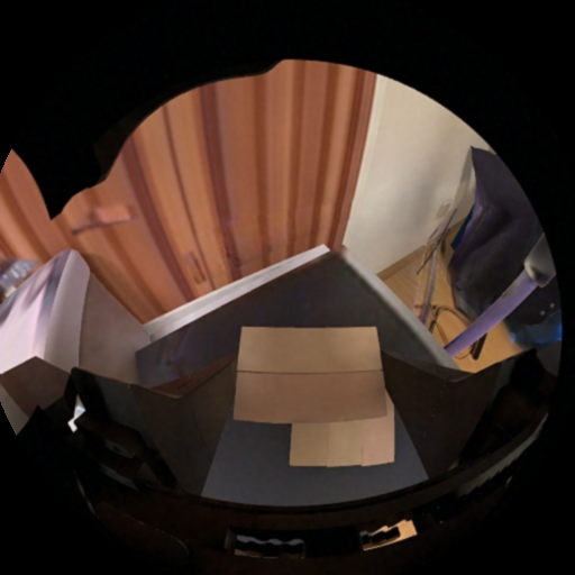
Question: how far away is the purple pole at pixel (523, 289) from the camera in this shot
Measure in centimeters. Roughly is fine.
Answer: ~17 centimeters

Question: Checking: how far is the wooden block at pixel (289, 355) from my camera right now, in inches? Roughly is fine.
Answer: ~4 inches

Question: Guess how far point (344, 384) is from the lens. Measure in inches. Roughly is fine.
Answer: ~4 inches

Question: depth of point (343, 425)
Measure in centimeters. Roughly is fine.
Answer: ~12 centimeters

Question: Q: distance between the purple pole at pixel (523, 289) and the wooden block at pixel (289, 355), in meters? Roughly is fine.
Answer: ~0.35 meters

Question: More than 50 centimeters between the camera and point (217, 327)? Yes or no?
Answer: no

